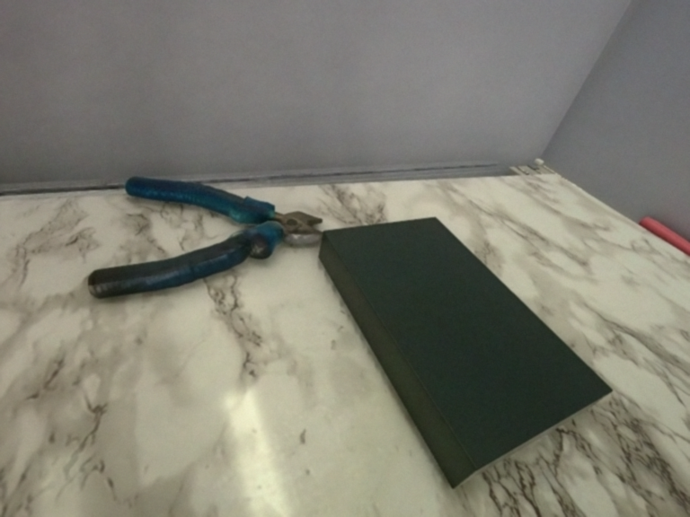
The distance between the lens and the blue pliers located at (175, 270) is 20.1 cm.
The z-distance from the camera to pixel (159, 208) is 26.5 cm.
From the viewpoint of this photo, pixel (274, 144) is 36.2 cm away.
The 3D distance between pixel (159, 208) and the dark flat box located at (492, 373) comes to 25.4 cm.
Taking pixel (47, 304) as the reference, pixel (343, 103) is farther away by 18.0 cm.
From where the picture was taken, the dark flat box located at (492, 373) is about 17.5 cm away.
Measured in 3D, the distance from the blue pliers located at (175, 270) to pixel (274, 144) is 20.6 cm.
